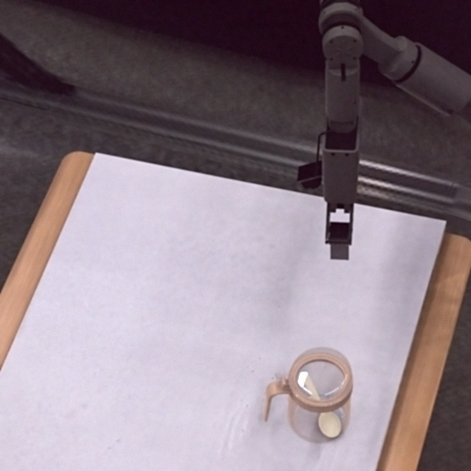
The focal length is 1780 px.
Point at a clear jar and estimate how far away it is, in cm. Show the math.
Position in the image: (310, 395)
Endpoints: (266, 388), (350, 399)
Apparent size = sqrt((350 - 266)^2 + (399 - 388)^2) = 85 px
Real size ≈ 10.6 cm
Depth = focal length * real size / apparent size = 1780 * 10.6 / 85 = 222.0 cm
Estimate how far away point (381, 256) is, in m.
2.447
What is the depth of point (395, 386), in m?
2.317
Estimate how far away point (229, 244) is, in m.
2.462
